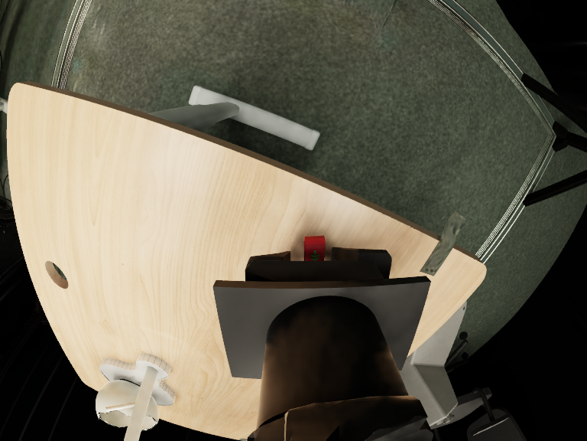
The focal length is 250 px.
What's the image-vertical offset of the white stand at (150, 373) from the gripper's line in the wrist camera? (in m) down by 0.218
What's the image-vertical offset of the spot at (132, 285) from the gripper's line in the wrist camera? (in m) down by 0.048
What's the image-vertical offset of the spot at (162, 332) from the gripper's line in the wrist camera? (in m) down by 0.128
What's the image-vertical offset of the spot at (121, 356) from the gripper's line in the wrist camera? (in m) down by 0.228
How far must the jaws travel forward to reach the level of the white stand? (in m) Leave out the unit. 0.019
Estimate depth: the spot at (162, 332). (in m) Leave out the unit. 0.276
In the left-right direction, how far is the spot at (162, 332) from the fingers? (in m) left by 0.185
